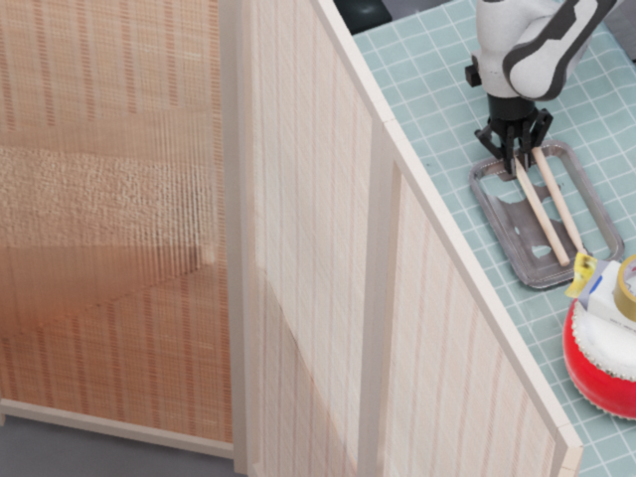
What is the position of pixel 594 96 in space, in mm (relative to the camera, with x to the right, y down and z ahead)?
(459, -235, 4531)

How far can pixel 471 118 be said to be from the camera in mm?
4502

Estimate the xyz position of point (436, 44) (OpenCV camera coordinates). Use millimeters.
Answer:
(199, -326, 4585)

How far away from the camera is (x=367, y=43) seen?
180.52 inches

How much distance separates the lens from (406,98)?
4.523m

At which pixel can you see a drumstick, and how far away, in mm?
[561,203], 4382 mm

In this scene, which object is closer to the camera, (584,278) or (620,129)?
(584,278)

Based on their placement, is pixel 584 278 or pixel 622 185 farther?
pixel 622 185

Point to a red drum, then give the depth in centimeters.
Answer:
(619, 371), 409.6 centimeters

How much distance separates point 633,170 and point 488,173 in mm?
237

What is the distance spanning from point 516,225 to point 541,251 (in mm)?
64

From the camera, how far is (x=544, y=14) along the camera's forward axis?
419.5cm

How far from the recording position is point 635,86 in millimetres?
4540

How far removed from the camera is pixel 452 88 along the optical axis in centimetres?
453.5

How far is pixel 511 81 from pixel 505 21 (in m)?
0.108

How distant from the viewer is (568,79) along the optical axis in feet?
14.922

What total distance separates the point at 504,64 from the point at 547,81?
0.250ft

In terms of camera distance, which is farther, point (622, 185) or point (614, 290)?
point (622, 185)

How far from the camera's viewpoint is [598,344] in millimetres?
4117
